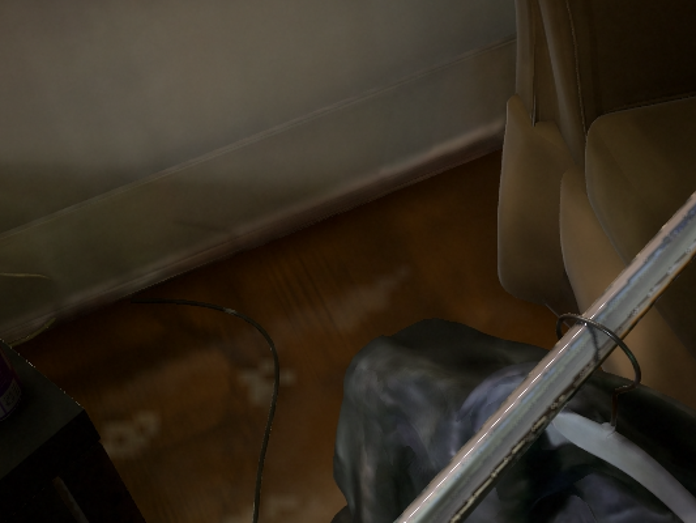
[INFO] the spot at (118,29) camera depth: 1.58 m
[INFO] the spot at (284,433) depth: 1.63 m
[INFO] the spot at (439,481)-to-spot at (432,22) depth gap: 1.25 m
